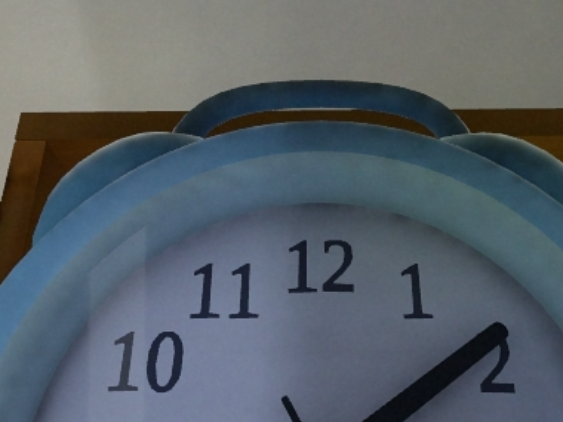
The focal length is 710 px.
The camera depth at the surface at <39, 200> is 0.155 metres.
Between the surface at <154, 116> and the surface at <531, 234>, the one more in the foreground is the surface at <531, 234>.
The estimated depth of the surface at <12, 366> from the camera is 0.082 metres.
The camera is separated from the surface at <338, 136> by 0.093 metres.
The real-world distance between the surface at <39, 200> and the surface at <551, 125> is approximately 0.112 metres.
The surface at <86, 273> lies at roughly 0.088 metres from the camera.
